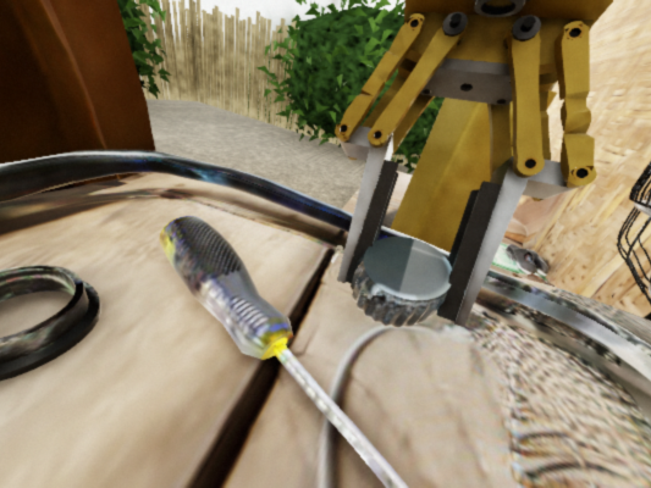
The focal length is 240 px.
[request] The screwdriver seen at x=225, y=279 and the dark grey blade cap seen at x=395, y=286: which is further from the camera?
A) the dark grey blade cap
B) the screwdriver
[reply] B)
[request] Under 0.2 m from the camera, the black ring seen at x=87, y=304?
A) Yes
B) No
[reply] A)
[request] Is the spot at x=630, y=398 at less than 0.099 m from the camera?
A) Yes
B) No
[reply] B)
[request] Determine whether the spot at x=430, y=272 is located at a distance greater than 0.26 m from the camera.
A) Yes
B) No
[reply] B)
